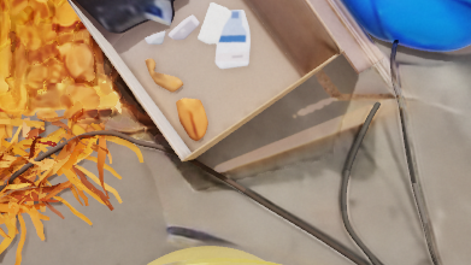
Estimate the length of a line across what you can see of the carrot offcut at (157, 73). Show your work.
Actual span ≈ 5.5 cm
Endpoints: (145, 64), (177, 88)
Apparent span = sqrt((177 - 145)^2 + (88 - 64)^2) = 40 px
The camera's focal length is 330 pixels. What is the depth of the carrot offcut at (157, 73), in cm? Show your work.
Distance = focal length * actual span / apparent span = 330 * 5.5 / 40 = 45.4 cm
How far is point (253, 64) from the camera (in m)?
0.415
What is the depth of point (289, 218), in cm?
44.9
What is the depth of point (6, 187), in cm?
42.3
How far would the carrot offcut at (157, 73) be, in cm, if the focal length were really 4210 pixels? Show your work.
Distance = focal length * actual span / apparent span = 4210 * 5.5 / 40 = 578.9 cm
